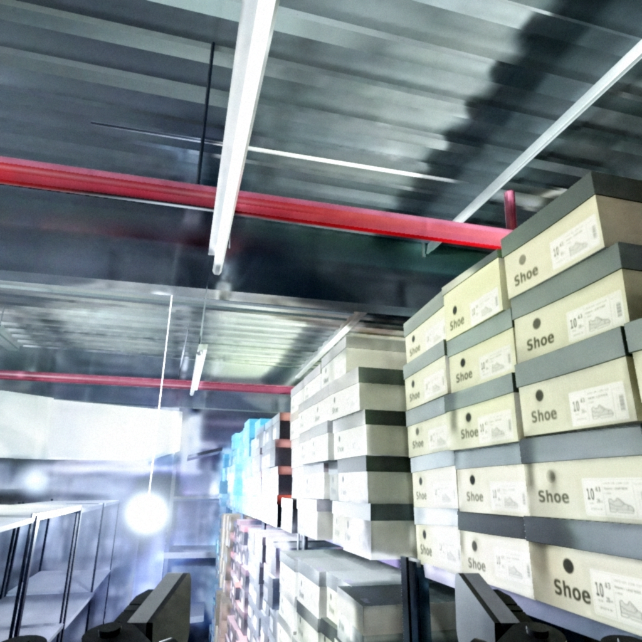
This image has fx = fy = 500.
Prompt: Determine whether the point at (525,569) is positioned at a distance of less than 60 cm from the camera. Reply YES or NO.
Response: NO

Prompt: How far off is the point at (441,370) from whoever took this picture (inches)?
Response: 42.9 in

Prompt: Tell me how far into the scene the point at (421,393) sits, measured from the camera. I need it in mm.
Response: 1177 mm

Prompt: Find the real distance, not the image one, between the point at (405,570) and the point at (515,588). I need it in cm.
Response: 35.1 cm

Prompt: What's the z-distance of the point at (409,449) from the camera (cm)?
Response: 123.0 cm

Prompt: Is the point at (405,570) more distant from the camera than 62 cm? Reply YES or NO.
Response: YES

